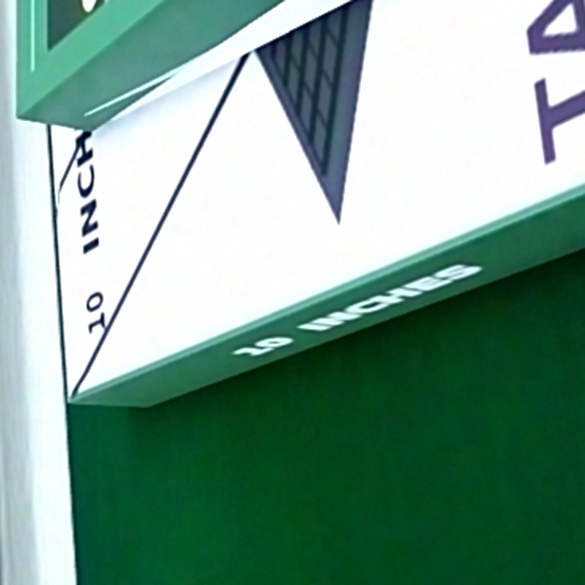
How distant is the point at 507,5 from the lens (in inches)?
11.93

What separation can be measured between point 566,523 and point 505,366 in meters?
0.049

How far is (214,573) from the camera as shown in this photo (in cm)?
43.5

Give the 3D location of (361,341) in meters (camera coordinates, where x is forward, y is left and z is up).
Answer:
(0.386, -0.023, -0.016)

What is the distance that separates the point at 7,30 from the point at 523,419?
1.255 ft

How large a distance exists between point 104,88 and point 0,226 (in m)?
0.178

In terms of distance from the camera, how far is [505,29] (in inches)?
11.91

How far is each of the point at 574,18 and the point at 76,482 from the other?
0.324m

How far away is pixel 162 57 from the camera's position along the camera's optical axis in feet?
1.261

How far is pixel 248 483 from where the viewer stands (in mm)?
424

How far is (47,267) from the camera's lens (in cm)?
55.5

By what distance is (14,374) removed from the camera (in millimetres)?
549

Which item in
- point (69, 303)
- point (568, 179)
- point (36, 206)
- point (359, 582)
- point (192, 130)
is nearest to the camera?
point (568, 179)

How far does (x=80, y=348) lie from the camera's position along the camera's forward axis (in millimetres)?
453

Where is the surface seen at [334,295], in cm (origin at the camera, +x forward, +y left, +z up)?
(34.3, -1.2, -0.1)

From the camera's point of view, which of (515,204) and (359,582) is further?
(359,582)

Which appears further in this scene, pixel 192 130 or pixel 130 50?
pixel 192 130
